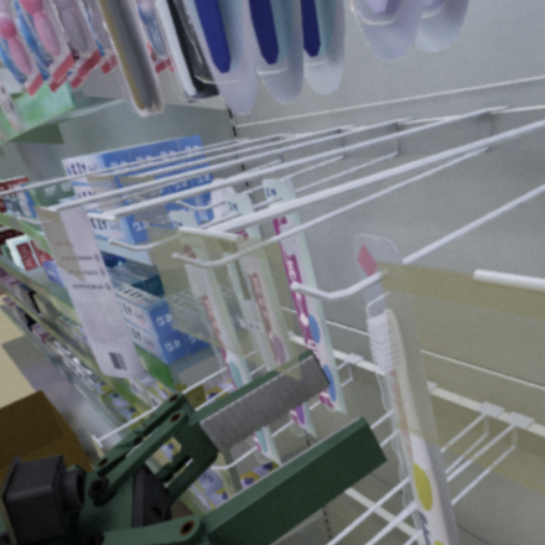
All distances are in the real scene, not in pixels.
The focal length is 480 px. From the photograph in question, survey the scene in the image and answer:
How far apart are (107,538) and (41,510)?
0.027 m

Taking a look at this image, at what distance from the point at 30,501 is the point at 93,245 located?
0.444 meters

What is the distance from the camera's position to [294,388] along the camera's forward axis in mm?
246

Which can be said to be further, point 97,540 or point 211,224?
point 211,224

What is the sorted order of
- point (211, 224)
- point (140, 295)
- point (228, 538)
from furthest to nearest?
point (140, 295) → point (211, 224) → point (228, 538)

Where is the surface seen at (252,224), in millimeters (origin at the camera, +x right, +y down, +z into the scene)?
(-6, -15, 165)

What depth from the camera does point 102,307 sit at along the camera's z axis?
0.635 m

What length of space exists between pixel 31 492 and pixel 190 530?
0.063m

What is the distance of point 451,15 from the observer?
0.192 metres

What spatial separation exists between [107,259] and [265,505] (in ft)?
4.368

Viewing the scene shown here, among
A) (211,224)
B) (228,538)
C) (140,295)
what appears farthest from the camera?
(140,295)

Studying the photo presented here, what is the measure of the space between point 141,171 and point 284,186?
43.9cm

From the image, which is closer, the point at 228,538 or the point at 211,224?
the point at 228,538

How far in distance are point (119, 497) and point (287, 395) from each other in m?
0.091

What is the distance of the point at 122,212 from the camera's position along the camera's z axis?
0.244 metres

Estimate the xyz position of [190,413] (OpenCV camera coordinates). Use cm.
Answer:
(-4.3, 7.6, 25.2)

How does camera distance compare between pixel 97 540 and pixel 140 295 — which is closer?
pixel 97 540

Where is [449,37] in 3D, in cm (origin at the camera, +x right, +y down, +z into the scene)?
(7.1, -9.2, 19.5)

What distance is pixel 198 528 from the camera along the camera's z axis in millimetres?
167

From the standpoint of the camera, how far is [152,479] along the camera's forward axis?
0.227 metres

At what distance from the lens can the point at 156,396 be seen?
3.336 ft

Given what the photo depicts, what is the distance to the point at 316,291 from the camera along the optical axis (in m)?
0.185

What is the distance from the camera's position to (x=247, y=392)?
0.794ft
